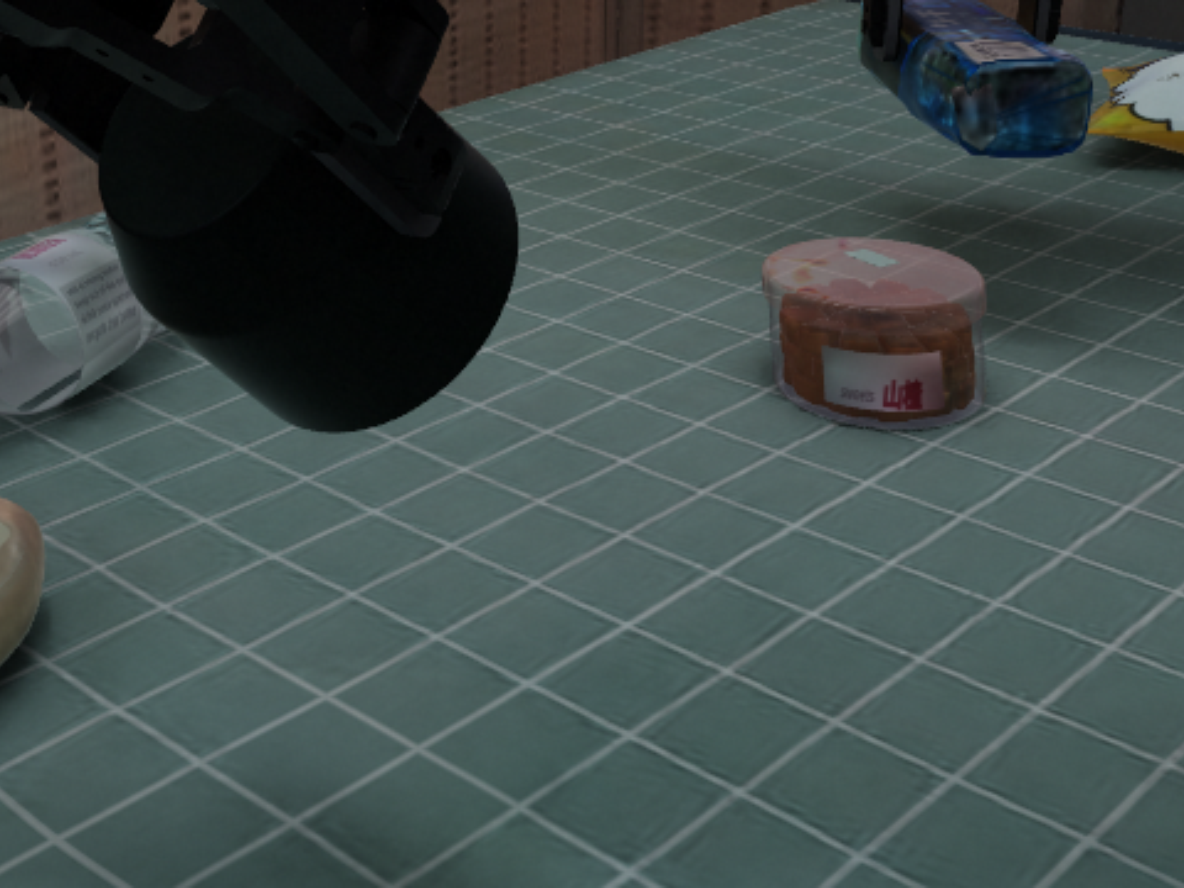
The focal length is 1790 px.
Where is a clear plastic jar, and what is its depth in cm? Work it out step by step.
Position in the image: (839, 358)
Opposite edges: (772, 364), (986, 377)
Apparent span = sqrt((986 - 772)**2 + (377 - 364)**2) = 214 px
Real span ~ 8.4 cm
Distance = focal length * real span / apparent span = 1790 * 8.4 / 214 = 70.3 cm
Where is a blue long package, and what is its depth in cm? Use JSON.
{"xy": [997, 112], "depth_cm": 73.9}
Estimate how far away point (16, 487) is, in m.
0.668
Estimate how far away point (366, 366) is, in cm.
37.7
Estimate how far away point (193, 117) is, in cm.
36.1
